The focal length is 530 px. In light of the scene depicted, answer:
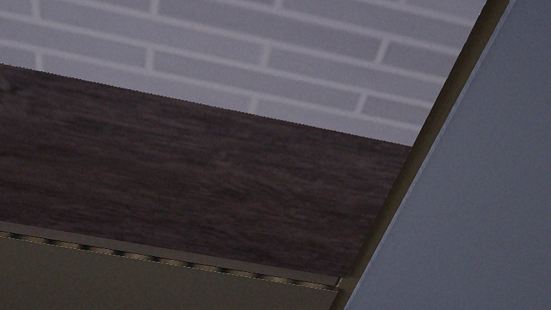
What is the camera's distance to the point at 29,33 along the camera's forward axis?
11.20 inches

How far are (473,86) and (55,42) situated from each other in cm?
23.5

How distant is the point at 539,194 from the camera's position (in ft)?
1.167

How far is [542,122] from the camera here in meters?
0.318

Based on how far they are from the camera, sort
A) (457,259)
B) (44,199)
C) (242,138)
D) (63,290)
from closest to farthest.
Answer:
(242,138)
(44,199)
(457,259)
(63,290)

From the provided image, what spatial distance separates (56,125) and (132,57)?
0.073 meters

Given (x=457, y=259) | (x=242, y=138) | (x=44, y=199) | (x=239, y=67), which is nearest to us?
(x=239, y=67)

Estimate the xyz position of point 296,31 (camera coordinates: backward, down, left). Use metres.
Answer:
(-0.279, -0.066, -0.011)

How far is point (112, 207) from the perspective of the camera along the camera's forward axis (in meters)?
0.368

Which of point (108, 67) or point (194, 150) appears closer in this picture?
point (108, 67)

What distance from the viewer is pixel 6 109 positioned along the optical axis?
317 mm

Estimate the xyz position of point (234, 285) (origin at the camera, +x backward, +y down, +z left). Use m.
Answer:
(-0.422, 0.105, 0.032)

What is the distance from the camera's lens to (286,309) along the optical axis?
1.445ft

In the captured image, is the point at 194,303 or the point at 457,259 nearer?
the point at 457,259

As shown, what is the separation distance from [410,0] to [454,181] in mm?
137

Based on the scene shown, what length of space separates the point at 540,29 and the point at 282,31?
5.40 inches

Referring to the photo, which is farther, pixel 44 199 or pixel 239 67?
pixel 44 199

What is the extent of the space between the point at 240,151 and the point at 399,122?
0.099 metres

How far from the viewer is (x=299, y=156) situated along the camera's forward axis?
1.096ft

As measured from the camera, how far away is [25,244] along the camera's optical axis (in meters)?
0.396

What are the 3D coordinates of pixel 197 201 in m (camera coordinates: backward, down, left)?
(-0.362, 0.032, 0.053)

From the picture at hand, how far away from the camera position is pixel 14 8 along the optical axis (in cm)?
27.5

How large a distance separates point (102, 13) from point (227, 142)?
4.09 inches
